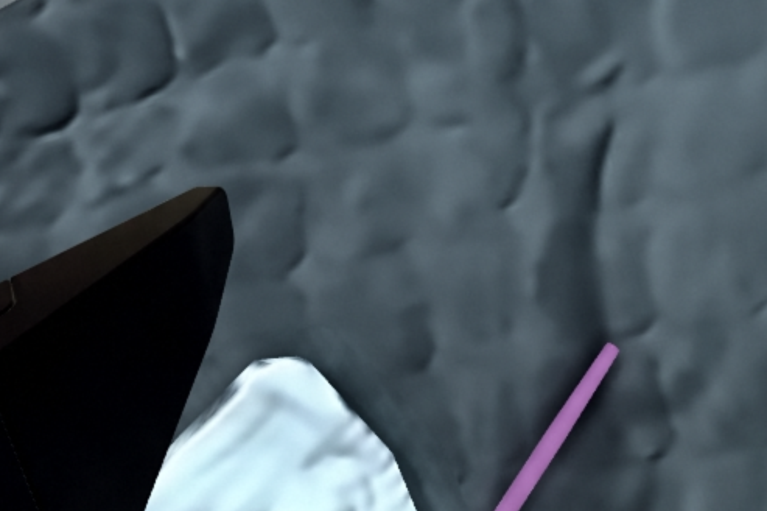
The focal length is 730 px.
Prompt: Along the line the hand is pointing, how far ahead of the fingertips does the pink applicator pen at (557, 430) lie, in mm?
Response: 101

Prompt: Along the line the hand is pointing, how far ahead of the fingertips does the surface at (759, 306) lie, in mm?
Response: 120

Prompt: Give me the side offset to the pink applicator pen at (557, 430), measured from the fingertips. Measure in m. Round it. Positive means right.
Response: +0.03

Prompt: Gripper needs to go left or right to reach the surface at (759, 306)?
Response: right

